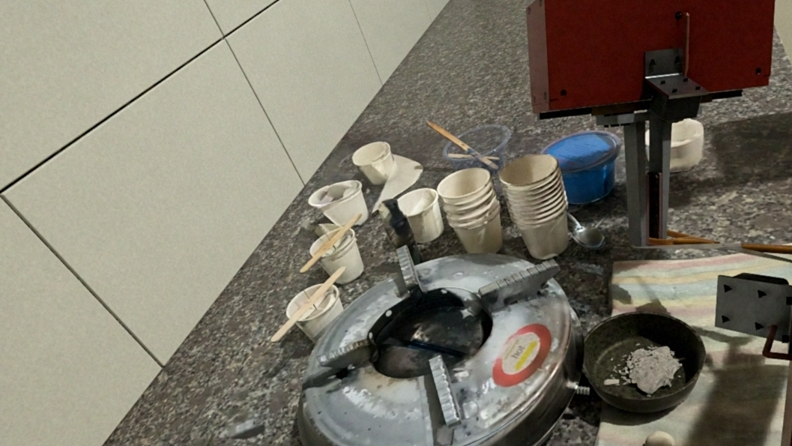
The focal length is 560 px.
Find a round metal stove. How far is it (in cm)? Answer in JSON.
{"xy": [444, 339], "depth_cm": 43.8}
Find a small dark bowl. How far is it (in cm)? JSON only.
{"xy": [620, 338], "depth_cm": 44.2}
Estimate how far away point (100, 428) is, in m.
0.572
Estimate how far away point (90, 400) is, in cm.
56.4
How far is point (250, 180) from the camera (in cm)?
79.4
